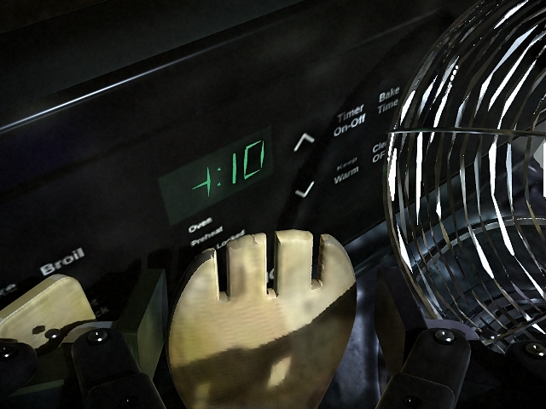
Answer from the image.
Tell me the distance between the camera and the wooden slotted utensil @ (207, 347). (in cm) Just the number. 15.9
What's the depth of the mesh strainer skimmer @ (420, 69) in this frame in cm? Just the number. 19.0
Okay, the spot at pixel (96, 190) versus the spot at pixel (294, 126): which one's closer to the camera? spot at pixel (96, 190)
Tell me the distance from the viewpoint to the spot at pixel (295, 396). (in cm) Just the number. 18.4
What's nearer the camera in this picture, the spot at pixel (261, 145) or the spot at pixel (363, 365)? spot at pixel (261, 145)
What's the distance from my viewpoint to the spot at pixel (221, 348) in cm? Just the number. 16.0
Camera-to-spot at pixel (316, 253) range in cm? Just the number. 27.2
